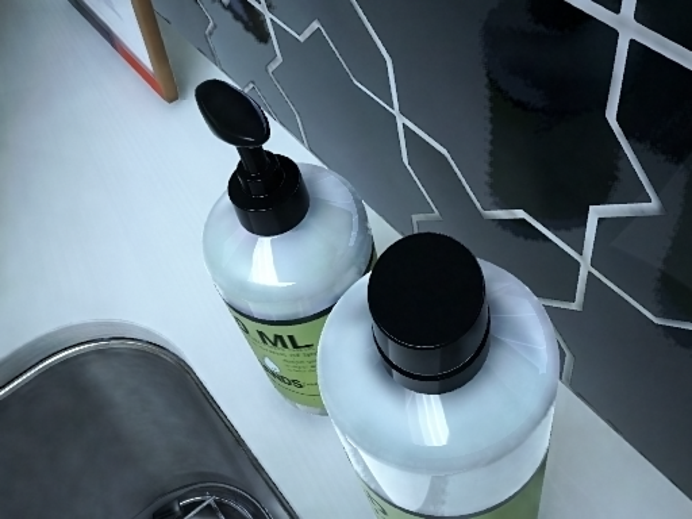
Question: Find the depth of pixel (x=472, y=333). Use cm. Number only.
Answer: 15.8

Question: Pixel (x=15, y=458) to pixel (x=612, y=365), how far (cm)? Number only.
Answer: 36.3

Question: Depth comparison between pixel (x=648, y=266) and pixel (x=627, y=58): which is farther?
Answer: pixel (x=648, y=266)

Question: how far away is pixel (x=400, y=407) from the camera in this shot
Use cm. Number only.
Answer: 17.3

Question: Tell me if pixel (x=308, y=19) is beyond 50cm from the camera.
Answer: No

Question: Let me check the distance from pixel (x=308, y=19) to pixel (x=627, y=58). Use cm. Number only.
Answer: 18.7

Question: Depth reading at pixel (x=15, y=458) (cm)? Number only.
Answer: 46.5

